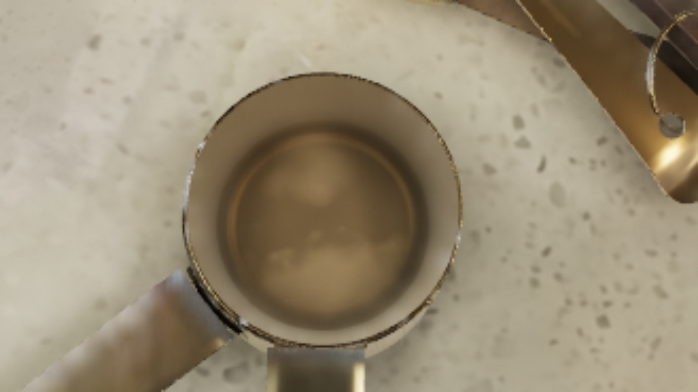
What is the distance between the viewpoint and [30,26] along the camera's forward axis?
0.850 feet

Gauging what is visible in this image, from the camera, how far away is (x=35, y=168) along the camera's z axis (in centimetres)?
25.0

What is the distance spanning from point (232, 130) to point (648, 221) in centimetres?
9.9

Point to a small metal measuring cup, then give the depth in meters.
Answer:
[291,189], 0.241 meters

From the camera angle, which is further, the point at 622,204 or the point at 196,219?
the point at 622,204

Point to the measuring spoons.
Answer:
[643, 62]

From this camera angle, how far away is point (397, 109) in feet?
0.715

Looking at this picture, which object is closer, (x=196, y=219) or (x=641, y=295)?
(x=196, y=219)

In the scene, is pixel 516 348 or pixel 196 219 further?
pixel 516 348

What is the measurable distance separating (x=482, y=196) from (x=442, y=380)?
4.3 centimetres

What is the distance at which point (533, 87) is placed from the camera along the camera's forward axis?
25.7 centimetres

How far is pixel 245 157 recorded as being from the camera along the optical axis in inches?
9.42

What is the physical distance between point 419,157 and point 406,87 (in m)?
0.032

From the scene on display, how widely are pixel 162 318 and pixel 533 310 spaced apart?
0.083 metres

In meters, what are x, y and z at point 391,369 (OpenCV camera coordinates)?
(0.009, 0.038, 0.239)

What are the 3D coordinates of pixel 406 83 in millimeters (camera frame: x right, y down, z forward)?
(14, -27, 257)

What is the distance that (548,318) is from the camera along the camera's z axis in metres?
0.242

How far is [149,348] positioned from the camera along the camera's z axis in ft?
0.687

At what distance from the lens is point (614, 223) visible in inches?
9.79
